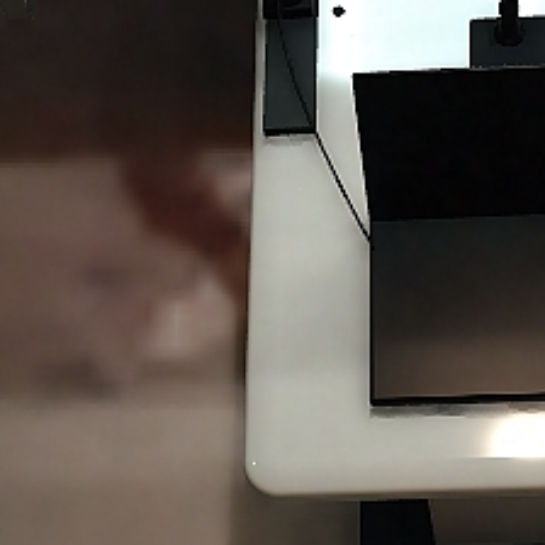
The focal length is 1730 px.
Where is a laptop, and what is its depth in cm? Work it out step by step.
Position in the image: (458, 161)
Edge pixels: (513, 65), (524, 401)
Apparent size = √((524 - 513)² + (401 - 65)²) = 336 px
True size ≈ 40.5 cm
Distance from the camera = focal length × true size / apparent size = 1730 × 40.5 / 336 = 208.5 cm
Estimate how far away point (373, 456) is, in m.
2.140
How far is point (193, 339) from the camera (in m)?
3.054
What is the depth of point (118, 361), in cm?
304.9
